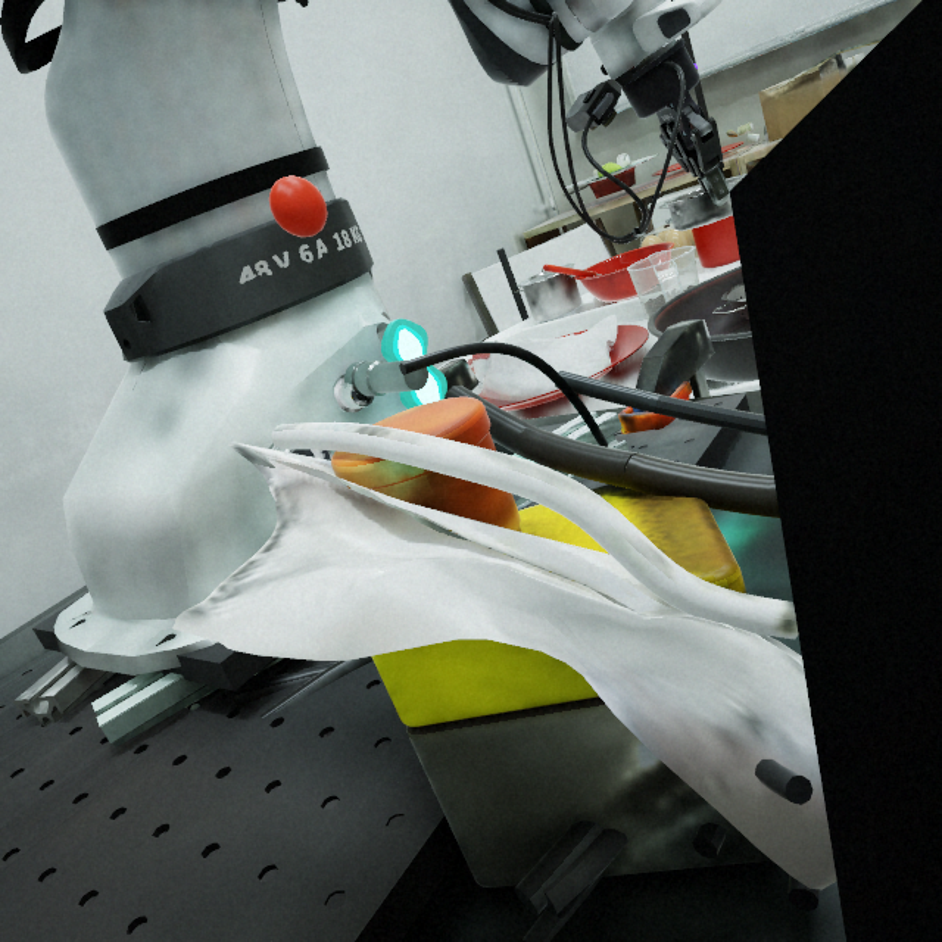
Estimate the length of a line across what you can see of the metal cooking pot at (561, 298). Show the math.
Real size ≈ 8.6 cm
Edges: (528, 304), (578, 289)
Size in pixels = √((578 − 528)² + (304 − 289)²) = 52 px
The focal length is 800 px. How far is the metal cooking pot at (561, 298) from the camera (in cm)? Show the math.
Depth = focal length × real size ÷ size in pixels = 800 × 8.6 ÷ 52 = 132.3 cm
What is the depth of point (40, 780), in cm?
30.0
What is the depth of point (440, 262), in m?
2.181
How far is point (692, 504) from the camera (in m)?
0.192
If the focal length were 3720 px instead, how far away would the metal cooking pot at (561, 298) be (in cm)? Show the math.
Depth = focal length × real size ÷ size in pixels = 3720 × 8.6 ÷ 52 = 615.2 cm
